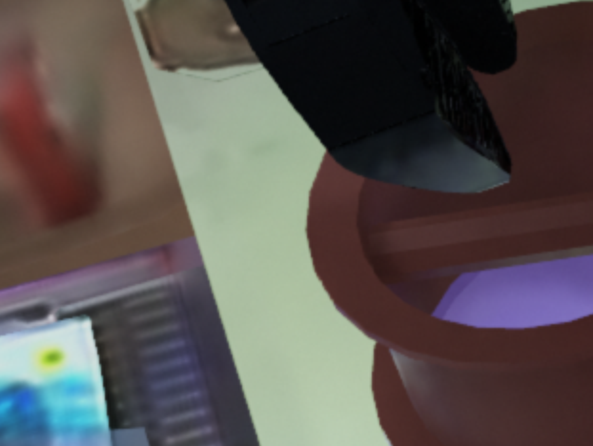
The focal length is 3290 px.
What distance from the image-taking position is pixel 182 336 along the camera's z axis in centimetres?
97.3

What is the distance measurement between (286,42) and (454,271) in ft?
0.386

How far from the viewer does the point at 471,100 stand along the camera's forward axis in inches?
28.26

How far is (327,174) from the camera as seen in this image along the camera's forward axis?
2.584 ft

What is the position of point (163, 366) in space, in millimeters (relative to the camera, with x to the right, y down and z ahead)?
(-39, 42, 965)

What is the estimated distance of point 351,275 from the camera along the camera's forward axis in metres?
0.762

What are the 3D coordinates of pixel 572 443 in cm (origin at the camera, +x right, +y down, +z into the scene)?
(6.4, 5.1, 75.7)

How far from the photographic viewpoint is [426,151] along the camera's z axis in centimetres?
70.4

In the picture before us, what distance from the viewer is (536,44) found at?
0.800 metres

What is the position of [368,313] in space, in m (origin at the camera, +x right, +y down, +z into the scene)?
(0.017, 0.021, 0.751)

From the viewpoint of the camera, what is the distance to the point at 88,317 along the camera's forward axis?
3.206ft

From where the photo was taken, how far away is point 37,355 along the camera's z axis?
0.969m

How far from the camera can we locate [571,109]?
0.814 metres
